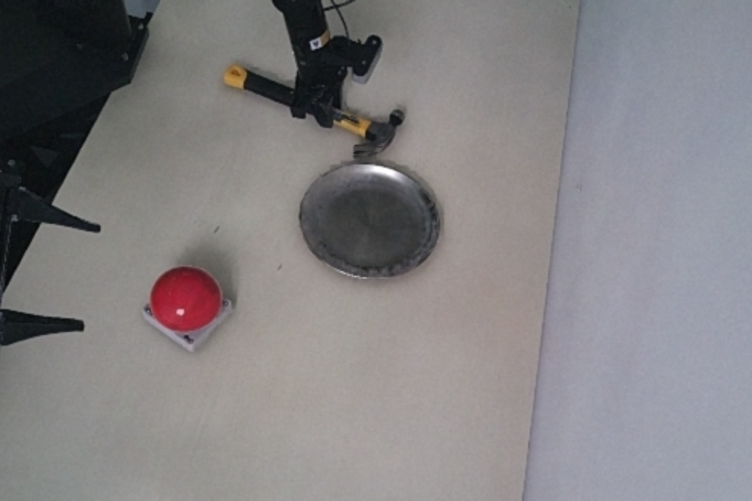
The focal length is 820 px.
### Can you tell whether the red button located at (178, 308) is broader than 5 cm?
yes

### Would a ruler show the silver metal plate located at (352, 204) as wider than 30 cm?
no

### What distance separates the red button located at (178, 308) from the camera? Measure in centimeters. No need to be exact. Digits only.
100

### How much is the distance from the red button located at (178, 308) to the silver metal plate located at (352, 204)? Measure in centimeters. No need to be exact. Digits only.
32

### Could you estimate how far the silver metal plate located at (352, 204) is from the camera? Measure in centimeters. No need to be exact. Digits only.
120

